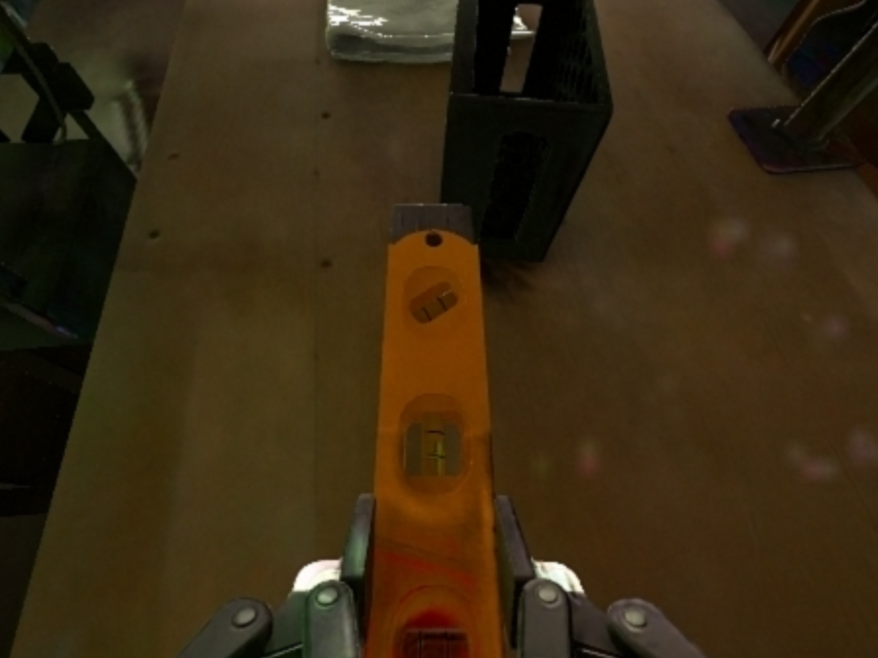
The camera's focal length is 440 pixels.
left/right distance from the fingertips to the black box @ x=571, y=122
Reply in plain English.

In the left-right direction, the black box @ x=571, y=122 is displaced from the claw by 6.7 cm to the right.

Tell me the along-axis distance from the gripper's tips to the black box @ x=571, y=122. Reply in plain English.

Counting only the direction the gripper points, the black box @ x=571, y=122 is ahead of the jaw tips by 8.2 cm.

